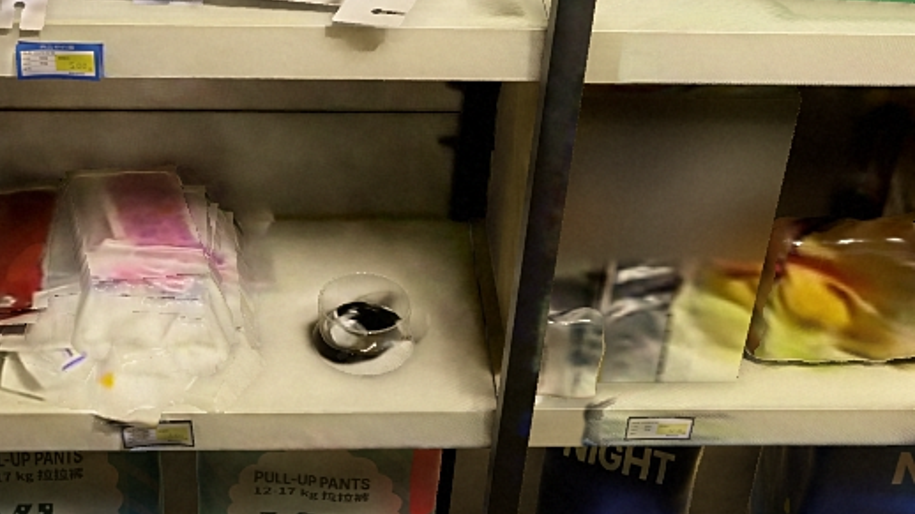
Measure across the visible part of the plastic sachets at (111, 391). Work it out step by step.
Physical span: about 7.6 cm
Endpoints: (109, 423), (116, 340)
Apparent span = sqrt((116 - 109)^2 + (423 - 340)^2) = 83 px
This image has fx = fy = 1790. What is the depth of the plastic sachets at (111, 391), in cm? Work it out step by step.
Distance = focal length * physical span / apparent span = 1790 * 7.6 / 83 = 163.9 cm
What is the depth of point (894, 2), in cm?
147.0
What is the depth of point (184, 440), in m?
1.675
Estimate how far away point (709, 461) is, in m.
2.182
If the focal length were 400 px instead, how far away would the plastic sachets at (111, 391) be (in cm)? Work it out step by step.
Distance = focal length * physical span / apparent span = 400 * 7.6 / 83 = 36.6 cm
